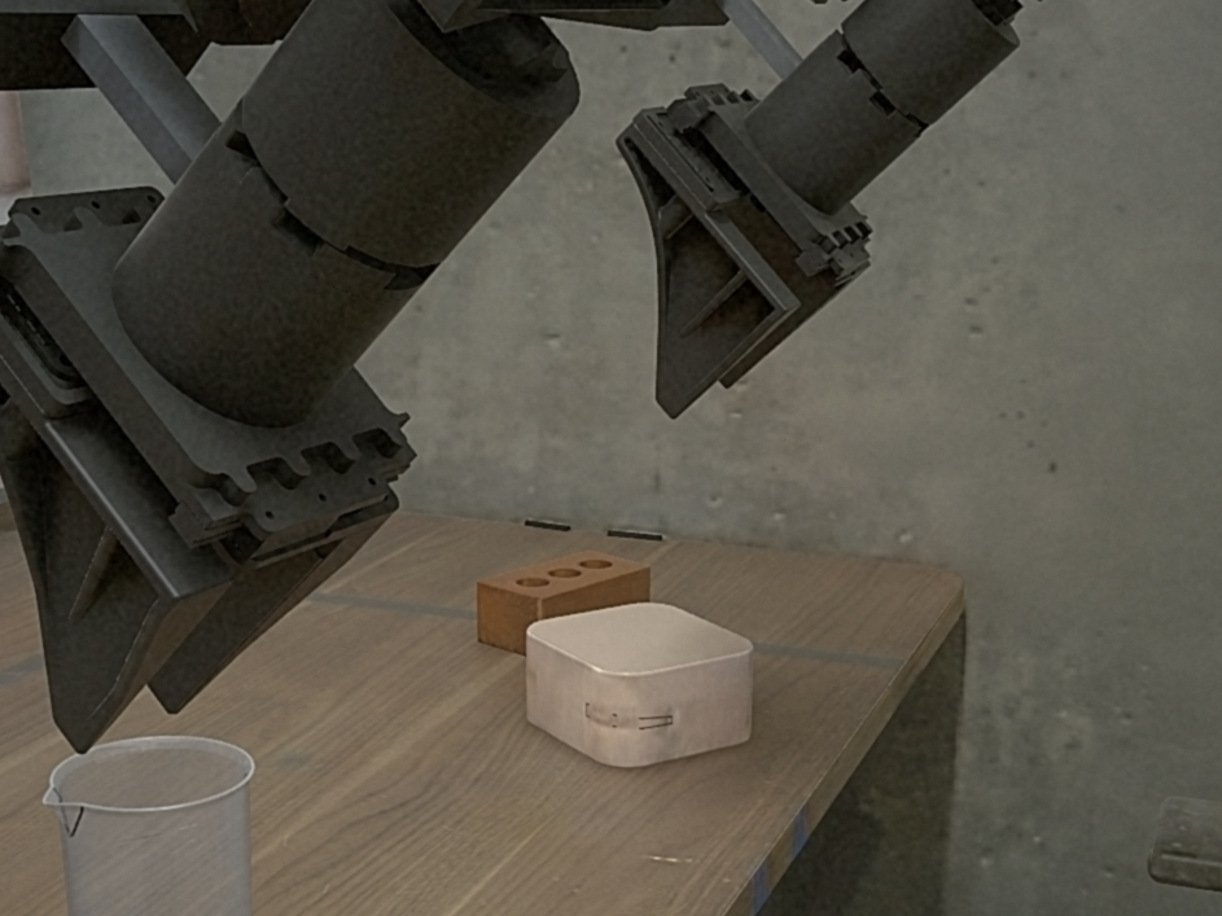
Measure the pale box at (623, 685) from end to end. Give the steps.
Actual span: about 12.3 cm
Edges: (526, 685), (752, 685)
Span in the image = 752 - 526 = 226 px
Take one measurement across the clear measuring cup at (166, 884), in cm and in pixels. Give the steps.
Actual span: about 6.9 cm
Edges: (65, 884), (251, 884)
Span in the image = 251 - 65 = 186 px
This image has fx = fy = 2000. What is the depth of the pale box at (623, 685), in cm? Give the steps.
Distance = focal length * actual span / span in the image = 2000 * 12.3 / 226 = 108.8 cm
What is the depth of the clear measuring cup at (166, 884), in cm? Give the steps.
Distance = focal length * actual span / span in the image = 2000 * 6.9 / 186 = 74.2 cm
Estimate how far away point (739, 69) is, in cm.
136.9
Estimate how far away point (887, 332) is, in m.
1.375
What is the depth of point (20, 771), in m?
1.018
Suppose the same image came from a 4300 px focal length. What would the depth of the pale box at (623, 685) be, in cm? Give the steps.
Distance = focal length * actual span / span in the image = 4300 * 12.3 / 226 = 234.0 cm
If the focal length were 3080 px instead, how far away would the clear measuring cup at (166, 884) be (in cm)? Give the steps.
Distance = focal length * actual span / span in the image = 3080 * 6.9 / 186 = 114.3 cm
